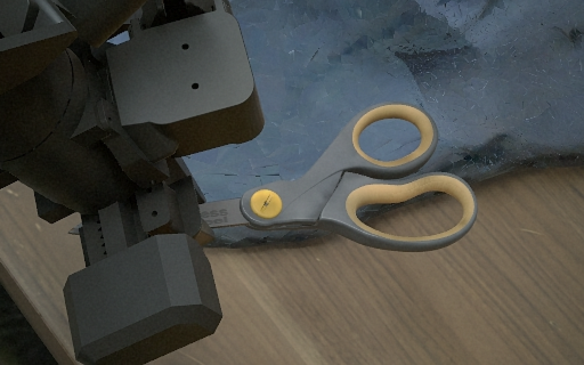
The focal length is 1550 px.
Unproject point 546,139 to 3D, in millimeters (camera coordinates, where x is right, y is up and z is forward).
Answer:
(157, 26, 958)

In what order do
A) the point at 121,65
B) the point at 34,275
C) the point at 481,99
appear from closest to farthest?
the point at 121,65 < the point at 34,275 < the point at 481,99

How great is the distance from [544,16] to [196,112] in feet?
1.357

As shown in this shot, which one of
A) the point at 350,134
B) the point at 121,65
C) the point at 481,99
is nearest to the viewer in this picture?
the point at 121,65

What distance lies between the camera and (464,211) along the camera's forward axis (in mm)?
777

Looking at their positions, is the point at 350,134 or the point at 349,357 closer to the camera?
the point at 350,134

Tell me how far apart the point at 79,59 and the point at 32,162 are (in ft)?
0.153

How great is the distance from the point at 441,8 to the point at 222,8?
290mm

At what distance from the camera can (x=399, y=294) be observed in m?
0.918

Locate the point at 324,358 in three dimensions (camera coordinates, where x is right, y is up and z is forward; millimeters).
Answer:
(19, -101, 886)

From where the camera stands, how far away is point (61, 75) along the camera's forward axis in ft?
1.990

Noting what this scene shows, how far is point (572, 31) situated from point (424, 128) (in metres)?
0.231

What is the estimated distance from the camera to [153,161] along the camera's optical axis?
2.101ft

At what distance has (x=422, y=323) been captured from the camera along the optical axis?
0.911 metres

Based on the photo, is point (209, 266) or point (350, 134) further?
point (350, 134)

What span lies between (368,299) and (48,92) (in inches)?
14.09

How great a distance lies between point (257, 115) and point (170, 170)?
0.311 ft

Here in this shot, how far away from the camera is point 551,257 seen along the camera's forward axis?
95.4 centimetres

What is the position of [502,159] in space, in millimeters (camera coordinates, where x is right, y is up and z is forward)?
(129, 14, 952)

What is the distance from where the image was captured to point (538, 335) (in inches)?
36.32

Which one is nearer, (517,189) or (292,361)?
(292,361)

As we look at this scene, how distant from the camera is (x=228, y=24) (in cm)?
64.5

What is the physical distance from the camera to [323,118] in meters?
0.917
